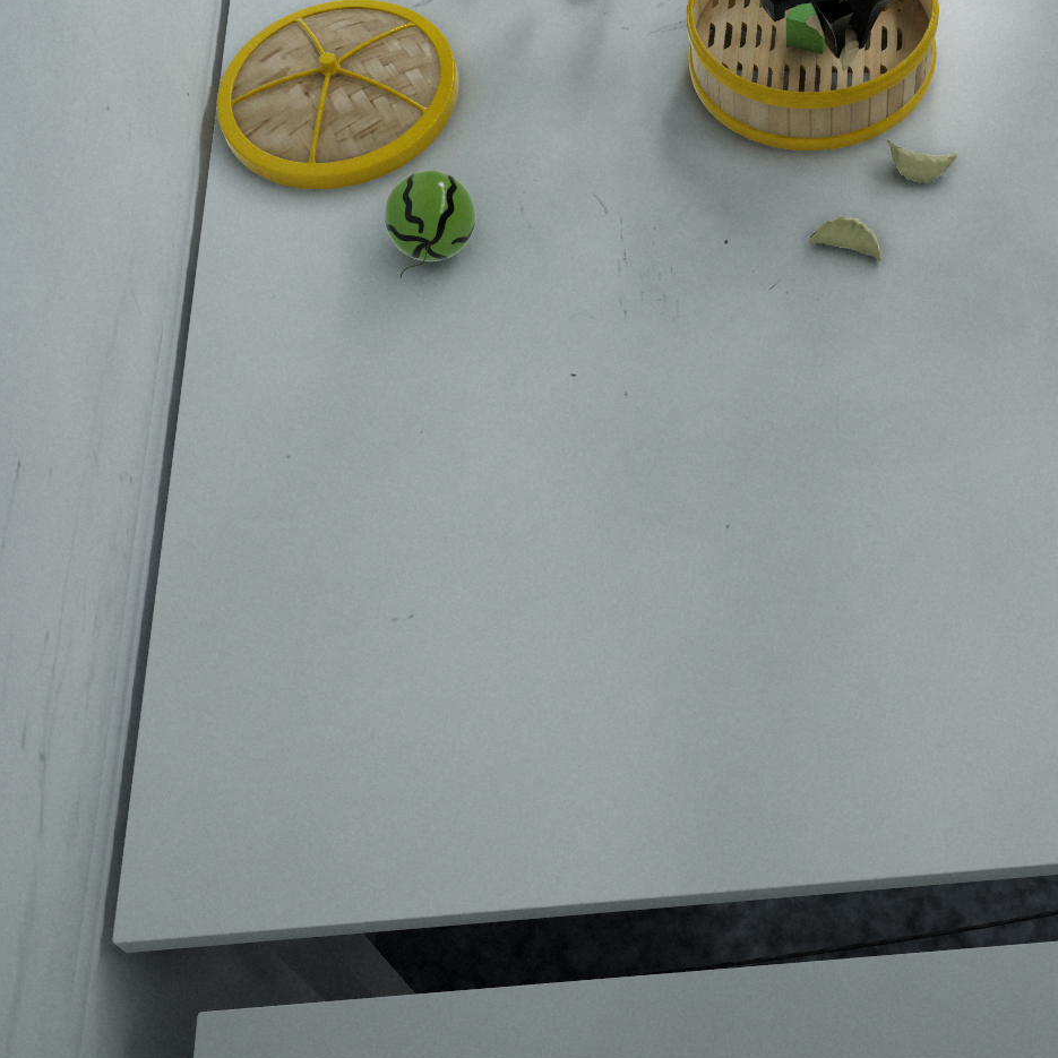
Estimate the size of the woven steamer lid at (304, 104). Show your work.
Actual span: about 21.6 cm
Edge pixels: (222, 132), (453, 55)
Span in the image = sqrt((453 - 222)^2 + (132 - 55)^2) = 243 px
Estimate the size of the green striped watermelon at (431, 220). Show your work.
Actual span: about 7.5 cm
Edge pixels: (416, 172), (443, 260)
Span in the image = sqrt((443 - 416)^2 + (260 - 172)^2) = 92 px
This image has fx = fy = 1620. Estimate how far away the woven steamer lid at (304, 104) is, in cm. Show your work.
Depth = focal length * actual span / span in the image = 1620 * 21.6 / 243 = 144.0 cm
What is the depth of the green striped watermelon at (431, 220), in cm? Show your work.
Depth = focal length * actual span / span in the image = 1620 * 7.5 / 92 = 132.1 cm
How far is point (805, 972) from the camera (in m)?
1.02
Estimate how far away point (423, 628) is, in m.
1.17
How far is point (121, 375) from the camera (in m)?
1.22
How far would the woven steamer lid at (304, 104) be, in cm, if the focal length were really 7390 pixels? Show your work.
Depth = focal length * actual span / span in the image = 7390 * 21.6 / 243 = 656.9 cm
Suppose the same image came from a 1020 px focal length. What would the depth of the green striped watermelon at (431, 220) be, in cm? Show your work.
Depth = focal length * actual span / span in the image = 1020 * 7.5 / 92 = 83.2 cm
